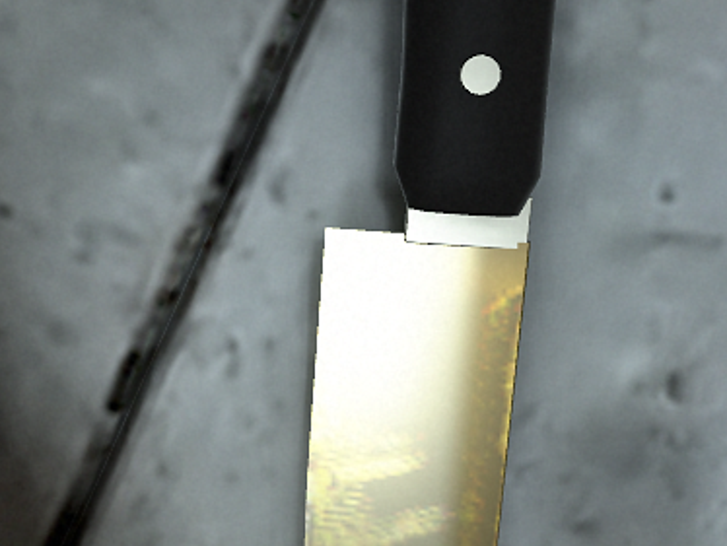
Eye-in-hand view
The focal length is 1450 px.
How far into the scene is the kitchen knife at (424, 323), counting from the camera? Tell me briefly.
It's roughly 159 mm from the lens.
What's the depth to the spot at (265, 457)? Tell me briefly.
Roughly 166 mm from the viewpoint.
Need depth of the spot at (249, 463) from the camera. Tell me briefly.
166 mm from the camera.
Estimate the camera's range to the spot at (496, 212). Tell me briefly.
I'd say 153 mm.
